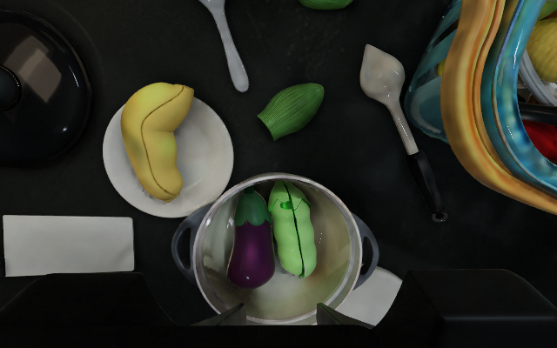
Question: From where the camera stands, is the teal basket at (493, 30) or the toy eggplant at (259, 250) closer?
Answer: The teal basket.

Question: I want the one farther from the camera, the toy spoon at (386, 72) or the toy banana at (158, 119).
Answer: The toy spoon.

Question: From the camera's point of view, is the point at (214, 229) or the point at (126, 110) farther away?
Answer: The point at (214, 229).

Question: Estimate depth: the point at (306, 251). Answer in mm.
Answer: Around 209 mm.

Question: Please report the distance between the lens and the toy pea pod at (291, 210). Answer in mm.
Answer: Around 205 mm.

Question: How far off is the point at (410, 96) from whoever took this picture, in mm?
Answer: Around 206 mm.

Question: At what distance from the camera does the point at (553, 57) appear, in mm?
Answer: Around 165 mm.

